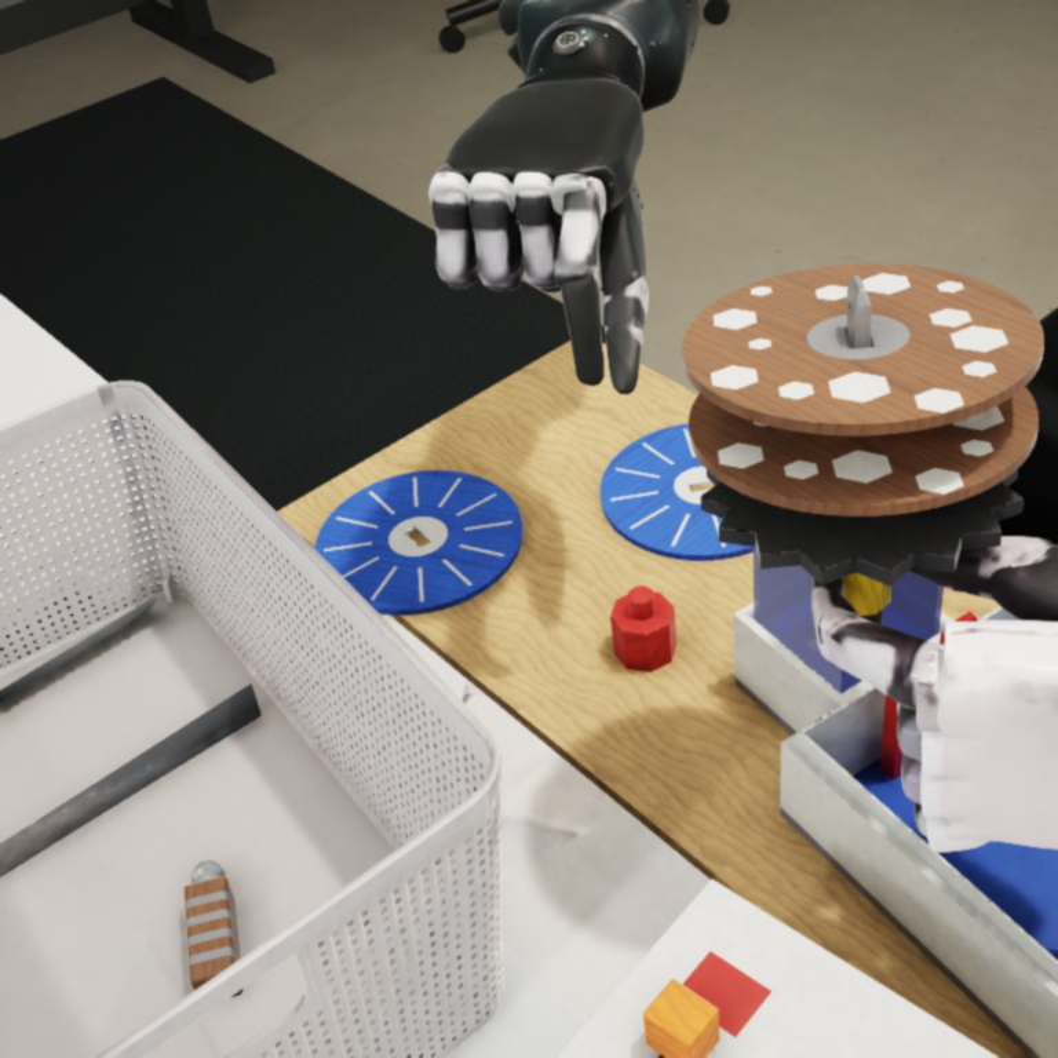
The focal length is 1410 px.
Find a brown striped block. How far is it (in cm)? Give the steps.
Location: (208, 919)
Opposite edges: (186, 926), (236, 922)
Size in the image = √((236 − 186)² + (926 − 922)²) = 50 px
Real size ≈ 2.0 cm
Distance from the camera = focal length × real size / size in the image = 1410 × 2.0 / 50 = 56.4 cm
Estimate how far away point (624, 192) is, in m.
0.57
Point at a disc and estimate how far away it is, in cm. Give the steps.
Location: (931, 356)
Opposite edges: (682, 349), (1043, 349)
Size in the image = 1043 − 682 = 361 px
Real size ≈ 11.1 cm
Distance from the camera = focal length × real size / size in the image = 1410 × 11.1 / 361 = 43.4 cm
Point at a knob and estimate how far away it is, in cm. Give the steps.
Location: (649, 627)
Opposite edges: (640, 585), (646, 671)
Size in the image = √((646 − 640)² + (671 − 585)²) = 86 px
Real size ≈ 4.3 cm
Distance from the camera = focal length × real size / size in the image = 1410 × 4.3 / 86 = 70.5 cm
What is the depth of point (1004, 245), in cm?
231.6
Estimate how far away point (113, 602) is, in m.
0.75
